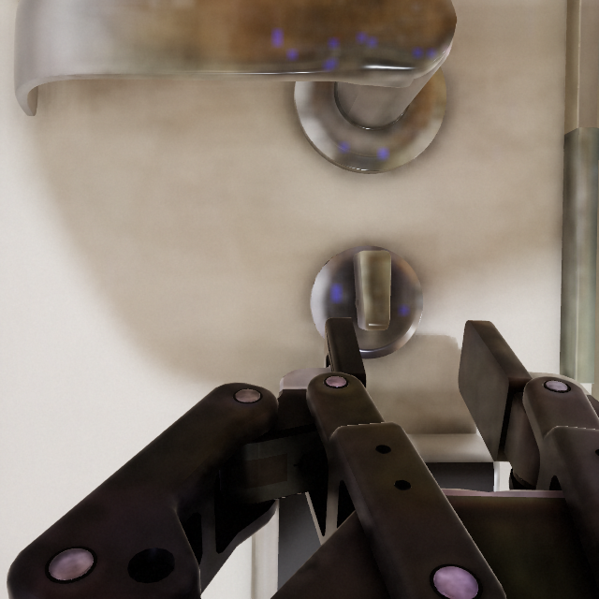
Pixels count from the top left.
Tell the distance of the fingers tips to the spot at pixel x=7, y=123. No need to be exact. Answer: About 15 cm.
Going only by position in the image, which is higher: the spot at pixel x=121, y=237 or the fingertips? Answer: The spot at pixel x=121, y=237.
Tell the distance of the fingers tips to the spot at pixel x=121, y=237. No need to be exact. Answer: About 10 cm.
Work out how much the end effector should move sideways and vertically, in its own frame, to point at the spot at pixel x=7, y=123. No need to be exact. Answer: 13 cm left, 6 cm up.
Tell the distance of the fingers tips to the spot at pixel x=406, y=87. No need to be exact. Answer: About 7 cm.
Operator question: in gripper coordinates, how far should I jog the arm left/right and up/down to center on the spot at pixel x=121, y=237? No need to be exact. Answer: 9 cm left, 2 cm up.
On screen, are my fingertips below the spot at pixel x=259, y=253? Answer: Yes.
